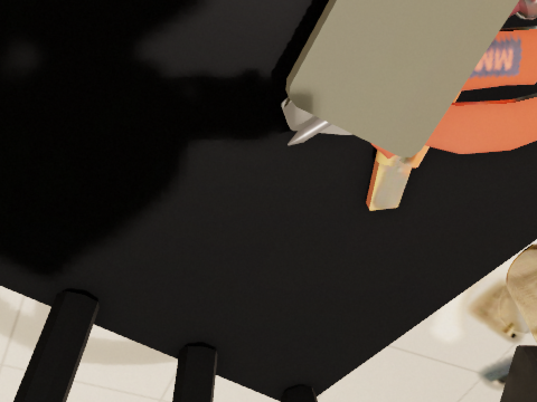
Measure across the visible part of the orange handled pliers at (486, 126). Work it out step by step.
True size ≈ 3.2 cm
Endpoints: (483, 101), (489, 151)
Apparent size = √((489 - 483)² + (151 - 101)²) = 50 px
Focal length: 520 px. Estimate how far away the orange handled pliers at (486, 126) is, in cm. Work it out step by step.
Distance from the camera = focal length · true size / apparent size = 520 · 3.2 / 50 = 33.3 cm
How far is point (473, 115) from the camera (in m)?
0.311
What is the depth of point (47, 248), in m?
0.358
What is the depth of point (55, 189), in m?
0.334
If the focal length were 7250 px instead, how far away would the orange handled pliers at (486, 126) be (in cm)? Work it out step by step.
Distance from the camera = focal length · true size / apparent size = 7250 · 3.2 / 50 = 464.0 cm
